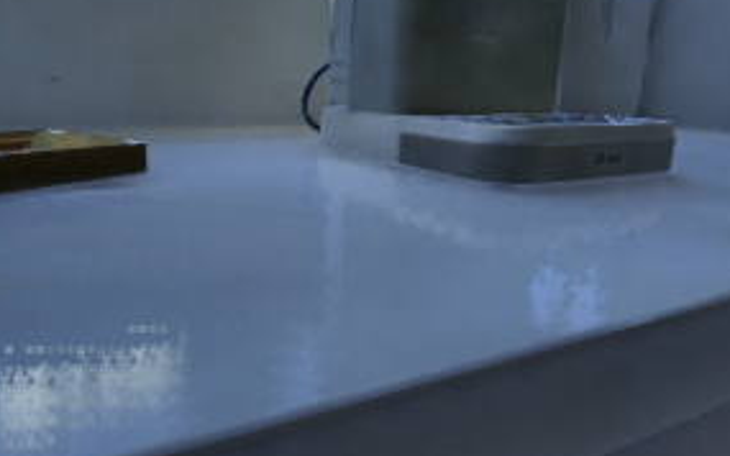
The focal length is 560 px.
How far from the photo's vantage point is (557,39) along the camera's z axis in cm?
51.4

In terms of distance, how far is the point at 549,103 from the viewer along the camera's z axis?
528 millimetres

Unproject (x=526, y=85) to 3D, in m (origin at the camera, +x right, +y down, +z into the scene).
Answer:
(0.135, -0.127, 0.507)

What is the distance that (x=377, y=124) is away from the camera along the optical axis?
464mm

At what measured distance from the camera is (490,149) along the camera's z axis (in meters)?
0.369

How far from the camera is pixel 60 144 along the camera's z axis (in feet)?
1.409

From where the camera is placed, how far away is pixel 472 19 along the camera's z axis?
1.495 feet

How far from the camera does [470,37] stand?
1.504ft

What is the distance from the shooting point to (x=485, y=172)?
0.374m

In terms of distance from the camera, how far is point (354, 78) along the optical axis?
490 mm

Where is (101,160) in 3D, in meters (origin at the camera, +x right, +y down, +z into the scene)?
(-0.175, -0.046, 0.347)
